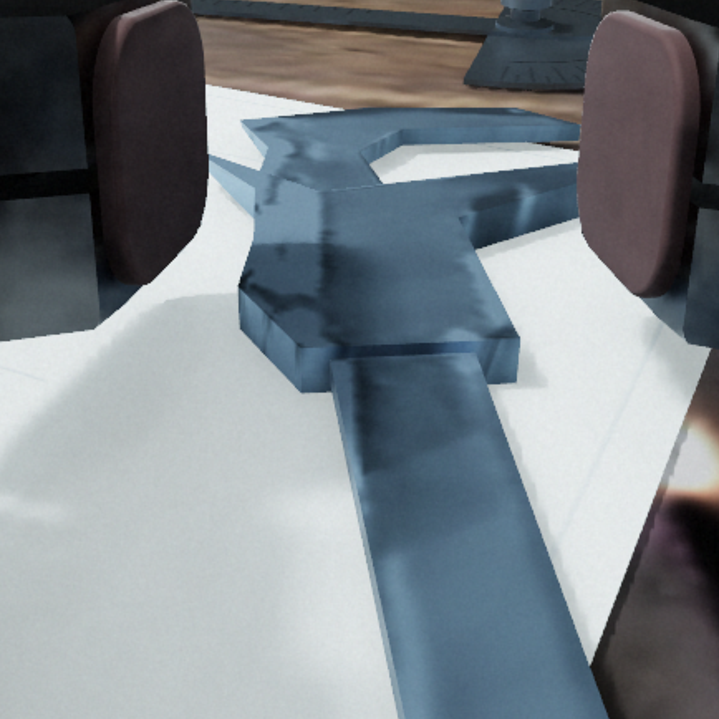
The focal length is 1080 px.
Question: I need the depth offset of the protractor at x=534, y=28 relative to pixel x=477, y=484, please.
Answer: Around 16.5 centimeters deeper.

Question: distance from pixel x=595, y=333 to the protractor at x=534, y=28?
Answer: It's about 15.3 centimeters.

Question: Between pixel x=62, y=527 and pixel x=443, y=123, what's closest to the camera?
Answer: Pixel x=62, y=527, by the look of it.

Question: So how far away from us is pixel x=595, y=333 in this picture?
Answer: 15.8 centimeters, roughly.

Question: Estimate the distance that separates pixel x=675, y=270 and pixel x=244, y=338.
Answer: My estimate is 6.5 centimeters.

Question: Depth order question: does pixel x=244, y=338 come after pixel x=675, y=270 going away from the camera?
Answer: yes

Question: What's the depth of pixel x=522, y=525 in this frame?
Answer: The camera is 11.4 centimeters from pixel x=522, y=525.

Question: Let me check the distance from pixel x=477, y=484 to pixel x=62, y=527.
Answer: Roughly 4.6 centimeters.

